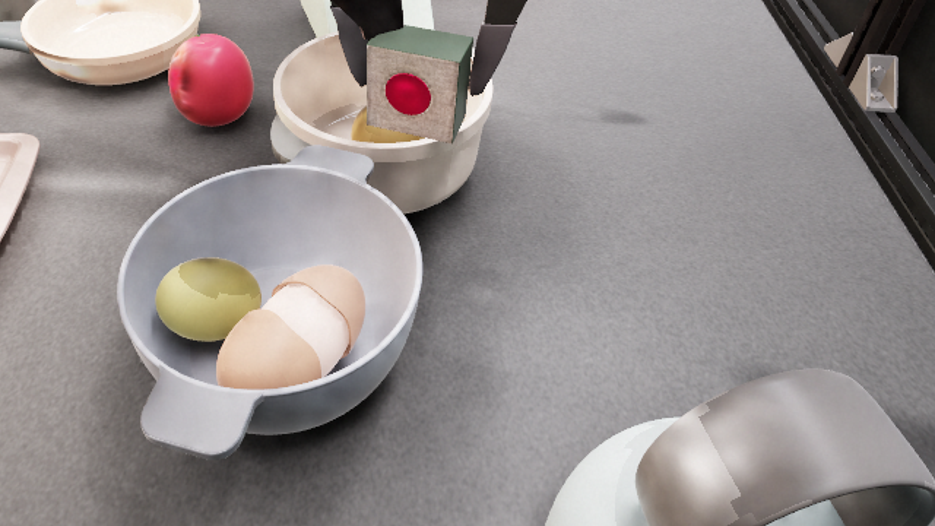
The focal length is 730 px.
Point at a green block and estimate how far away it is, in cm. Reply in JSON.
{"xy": [428, 60], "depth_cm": 26.6}
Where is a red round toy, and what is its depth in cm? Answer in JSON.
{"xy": [211, 69], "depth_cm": 41.7}
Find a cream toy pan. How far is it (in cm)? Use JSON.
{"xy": [136, 9], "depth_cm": 54.4}
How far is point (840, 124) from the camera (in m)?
0.460
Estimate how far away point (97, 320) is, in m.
0.336
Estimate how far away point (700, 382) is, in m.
0.314
